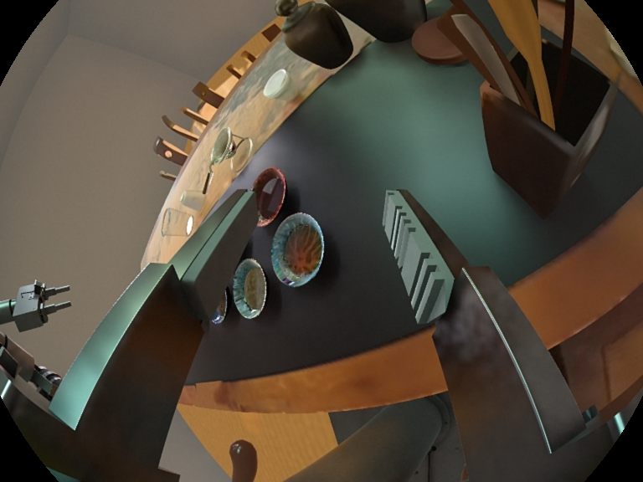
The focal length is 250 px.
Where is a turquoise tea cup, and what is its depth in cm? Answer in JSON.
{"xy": [257, 299], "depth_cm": 33.1}
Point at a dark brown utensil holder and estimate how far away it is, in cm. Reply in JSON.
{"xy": [547, 154], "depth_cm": 7.9}
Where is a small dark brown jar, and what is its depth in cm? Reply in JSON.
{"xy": [324, 45], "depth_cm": 25.8}
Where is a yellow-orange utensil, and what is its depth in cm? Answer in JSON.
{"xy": [532, 65], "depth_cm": 7.3}
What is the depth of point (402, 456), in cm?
28.8
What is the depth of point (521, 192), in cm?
14.5
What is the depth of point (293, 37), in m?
0.250
